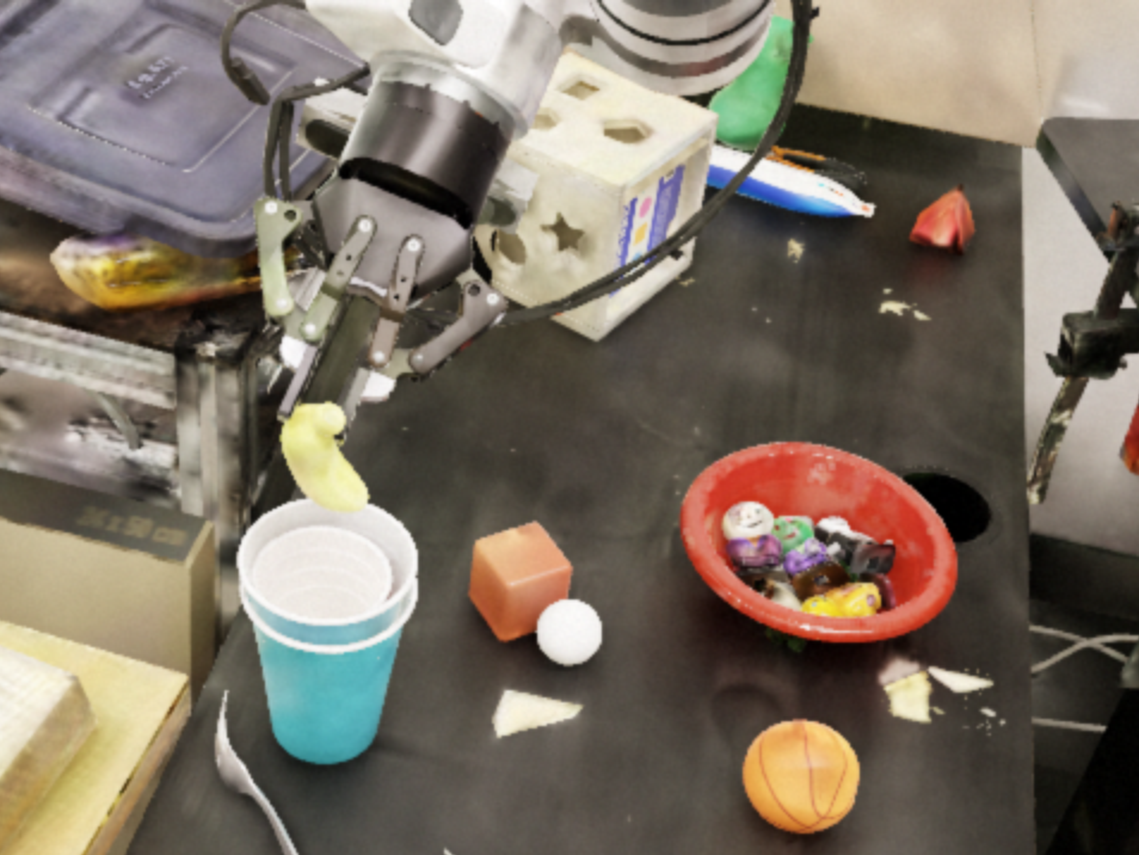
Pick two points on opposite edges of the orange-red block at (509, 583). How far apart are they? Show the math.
Actual size ≈ 6.4 cm
Edge pixels: (477, 606), (558, 549)
Size in the image = √((558 − 477)² + (606 − 549)²) = 99 px
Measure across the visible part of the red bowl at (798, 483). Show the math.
Actual size ≈ 17.7 cm
Edge pixels: (687, 490), (950, 595)
Size in the image = √((950 − 687)² + (595 − 490)²) = 283 px
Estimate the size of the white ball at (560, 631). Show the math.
Actual size ≈ 3.9 cm
Edge pixels: (537, 631), (601, 631)
Size in the image = 601 − 537 = 64 px
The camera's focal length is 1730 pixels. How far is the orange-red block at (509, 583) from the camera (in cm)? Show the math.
Depth = focal length × actual size / size in the image = 1730 × 6.4 / 99 = 111.8 cm
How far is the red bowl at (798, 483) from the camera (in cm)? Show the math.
Depth = focal length × actual size / size in the image = 1730 × 17.7 / 283 = 108.2 cm
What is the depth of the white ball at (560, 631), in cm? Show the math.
Depth = focal length × actual size / size in the image = 1730 × 3.9 / 64 = 105.4 cm
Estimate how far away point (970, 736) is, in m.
1.053
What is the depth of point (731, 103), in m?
1.489
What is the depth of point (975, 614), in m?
1.132
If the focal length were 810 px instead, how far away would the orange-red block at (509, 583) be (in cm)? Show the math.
Depth = focal length × actual size / size in the image = 810 × 6.4 / 99 = 52.4 cm
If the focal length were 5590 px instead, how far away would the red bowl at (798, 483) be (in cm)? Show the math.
Depth = focal length × actual size / size in the image = 5590 × 17.7 / 283 = 349.6 cm
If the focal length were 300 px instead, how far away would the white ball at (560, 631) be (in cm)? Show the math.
Depth = focal length × actual size / size in the image = 300 × 3.9 / 64 = 18.3 cm
